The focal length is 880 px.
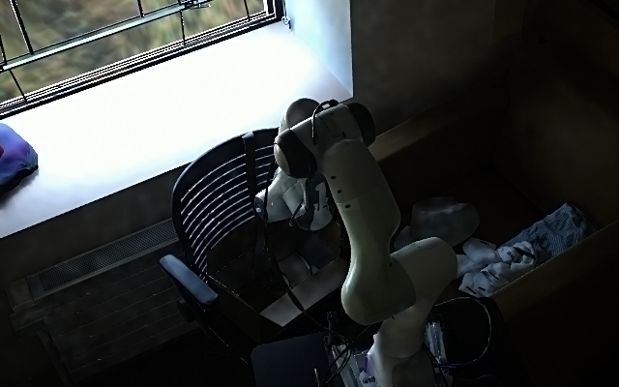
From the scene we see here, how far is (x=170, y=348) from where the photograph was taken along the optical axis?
3027mm

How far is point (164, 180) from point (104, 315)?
45.6 cm

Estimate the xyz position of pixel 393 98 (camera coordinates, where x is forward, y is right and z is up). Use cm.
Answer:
(279.0, 26.6, 30.3)

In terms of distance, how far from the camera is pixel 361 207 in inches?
66.34

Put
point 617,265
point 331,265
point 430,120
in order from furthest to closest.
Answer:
point 430,120, point 331,265, point 617,265

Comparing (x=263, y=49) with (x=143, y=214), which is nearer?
(x=143, y=214)

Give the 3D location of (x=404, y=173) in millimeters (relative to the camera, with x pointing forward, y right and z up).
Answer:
(2705, 294, 61)

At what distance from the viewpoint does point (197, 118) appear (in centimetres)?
267.5

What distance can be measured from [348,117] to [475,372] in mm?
695

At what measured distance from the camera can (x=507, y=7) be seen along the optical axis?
2.97 metres

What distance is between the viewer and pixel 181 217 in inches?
92.96

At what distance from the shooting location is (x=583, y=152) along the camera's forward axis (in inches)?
100.21

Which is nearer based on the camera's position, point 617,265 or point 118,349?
point 617,265

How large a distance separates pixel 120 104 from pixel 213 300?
0.81m

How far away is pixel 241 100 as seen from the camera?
2.72 m

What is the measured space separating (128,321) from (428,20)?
1.30 metres

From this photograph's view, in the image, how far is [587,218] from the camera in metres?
2.56
